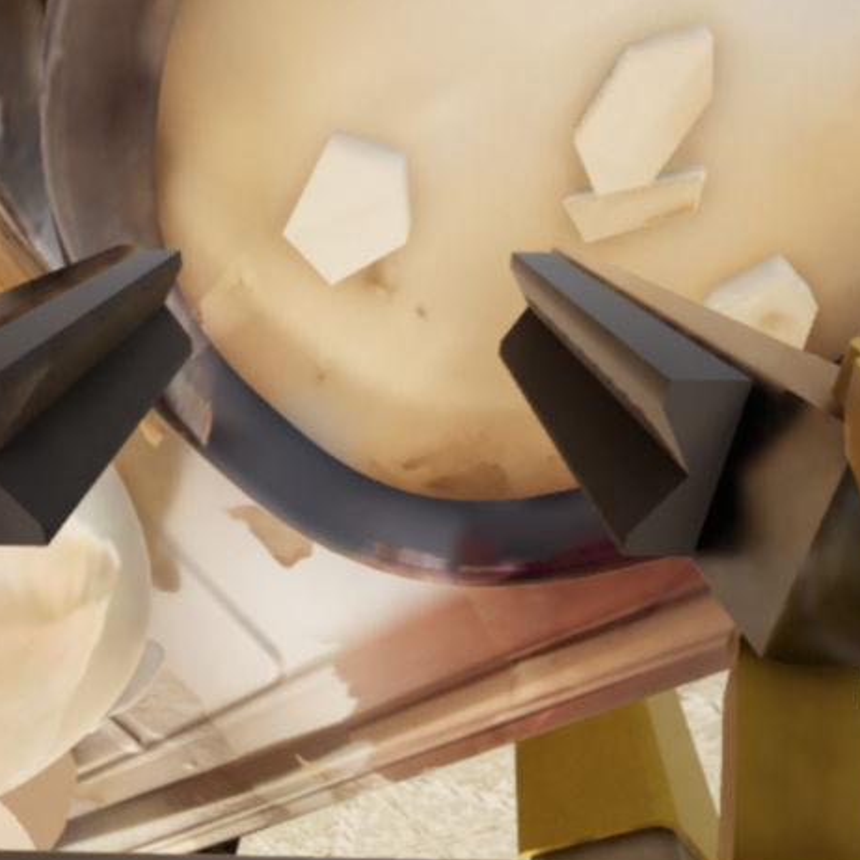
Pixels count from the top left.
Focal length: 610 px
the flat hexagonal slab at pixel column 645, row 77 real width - 28 mm
